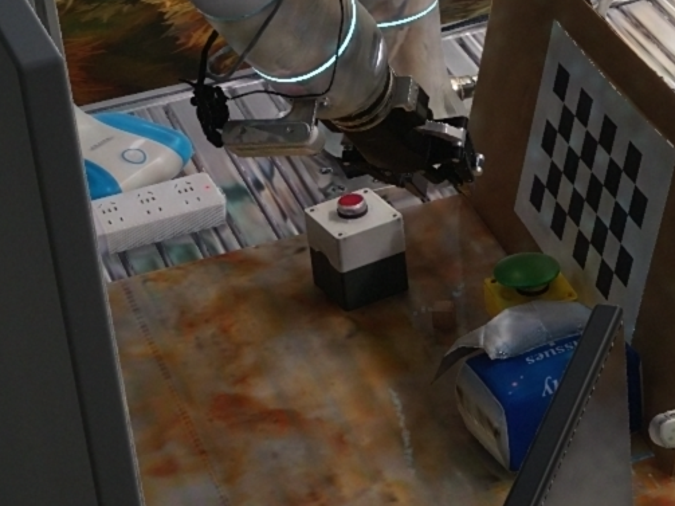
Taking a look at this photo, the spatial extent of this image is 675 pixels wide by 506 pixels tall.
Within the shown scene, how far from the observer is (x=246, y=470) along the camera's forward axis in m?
2.141

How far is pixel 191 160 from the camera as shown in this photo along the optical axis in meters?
2.662

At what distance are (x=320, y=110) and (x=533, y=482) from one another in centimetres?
69.0

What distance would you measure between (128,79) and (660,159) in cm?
135.5

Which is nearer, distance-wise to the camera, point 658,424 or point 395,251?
point 658,424

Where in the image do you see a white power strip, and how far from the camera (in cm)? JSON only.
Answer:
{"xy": [168, 210], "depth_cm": 250.6}

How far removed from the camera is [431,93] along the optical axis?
2554 millimetres

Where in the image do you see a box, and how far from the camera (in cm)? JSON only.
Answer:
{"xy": [354, 246], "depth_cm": 232.1}

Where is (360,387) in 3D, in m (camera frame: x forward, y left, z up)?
(2.237, -0.021, -0.124)

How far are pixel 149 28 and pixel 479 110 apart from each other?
1061mm

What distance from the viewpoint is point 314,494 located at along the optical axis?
2.099 metres

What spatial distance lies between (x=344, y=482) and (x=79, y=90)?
4.298 feet

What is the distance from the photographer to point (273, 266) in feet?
8.016

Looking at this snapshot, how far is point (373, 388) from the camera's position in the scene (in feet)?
7.326

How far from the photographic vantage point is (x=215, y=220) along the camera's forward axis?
252.0 cm

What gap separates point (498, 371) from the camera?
2.088 metres

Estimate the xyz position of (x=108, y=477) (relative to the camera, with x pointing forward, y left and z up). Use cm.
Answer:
(108.5, 10.3, -10.1)

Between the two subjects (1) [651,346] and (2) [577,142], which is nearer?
(1) [651,346]

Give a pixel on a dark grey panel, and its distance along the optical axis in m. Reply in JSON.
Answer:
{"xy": [581, 444], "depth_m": 1.411}

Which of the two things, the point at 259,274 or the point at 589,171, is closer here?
the point at 589,171
